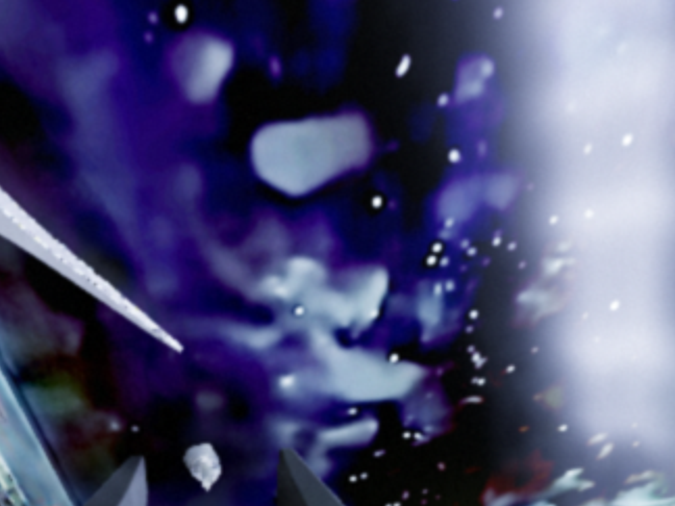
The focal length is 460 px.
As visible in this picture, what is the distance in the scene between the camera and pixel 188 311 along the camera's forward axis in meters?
0.093

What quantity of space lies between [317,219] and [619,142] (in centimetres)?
5.6

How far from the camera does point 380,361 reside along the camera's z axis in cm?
10.8

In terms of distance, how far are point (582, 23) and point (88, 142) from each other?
0.084 m

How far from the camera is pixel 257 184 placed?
3.52 inches

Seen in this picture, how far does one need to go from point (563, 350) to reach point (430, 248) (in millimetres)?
44

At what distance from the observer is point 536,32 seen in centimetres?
9.5

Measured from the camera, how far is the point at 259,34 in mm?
83

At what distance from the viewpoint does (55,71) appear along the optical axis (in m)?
0.075

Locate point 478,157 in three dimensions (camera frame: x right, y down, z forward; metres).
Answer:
(0.023, -0.015, 0.099)

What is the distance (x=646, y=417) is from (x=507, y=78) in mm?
94

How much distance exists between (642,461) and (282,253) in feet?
0.383

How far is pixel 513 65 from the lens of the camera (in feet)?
0.312

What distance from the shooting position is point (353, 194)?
95 mm

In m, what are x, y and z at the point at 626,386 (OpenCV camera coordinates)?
(0.066, 0.035, 0.127)

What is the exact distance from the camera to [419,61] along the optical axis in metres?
0.091

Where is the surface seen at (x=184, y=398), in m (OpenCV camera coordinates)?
(-0.036, 0.034, 0.099)
